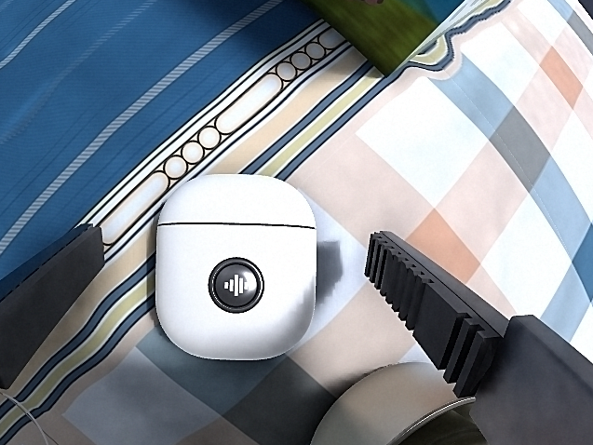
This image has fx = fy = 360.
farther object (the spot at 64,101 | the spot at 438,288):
The spot at 64,101.
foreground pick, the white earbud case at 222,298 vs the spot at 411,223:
The white earbud case at 222,298.
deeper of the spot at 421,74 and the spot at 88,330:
The spot at 421,74.
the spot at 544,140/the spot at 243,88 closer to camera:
The spot at 243,88.
